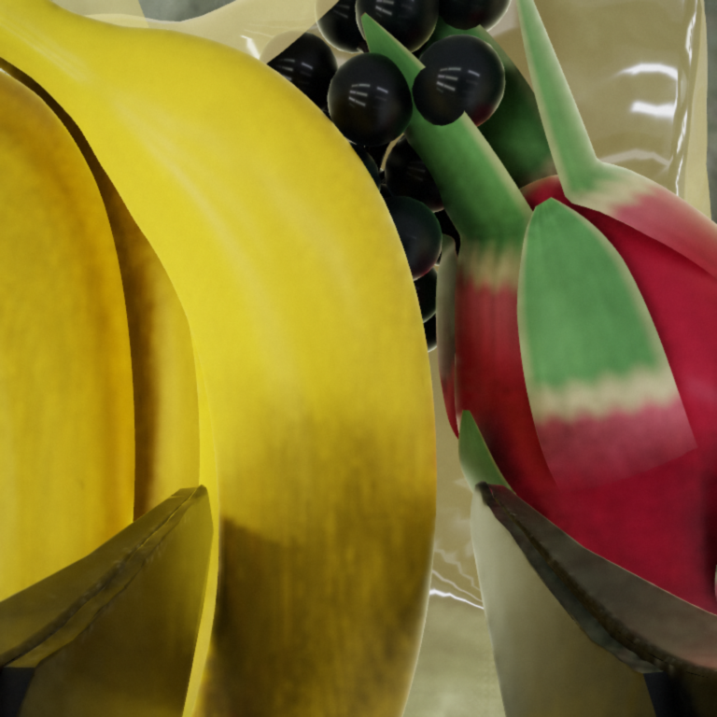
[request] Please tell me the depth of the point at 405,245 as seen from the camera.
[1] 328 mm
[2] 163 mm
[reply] [2] 163 mm
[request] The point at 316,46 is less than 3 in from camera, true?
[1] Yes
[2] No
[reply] [2] No
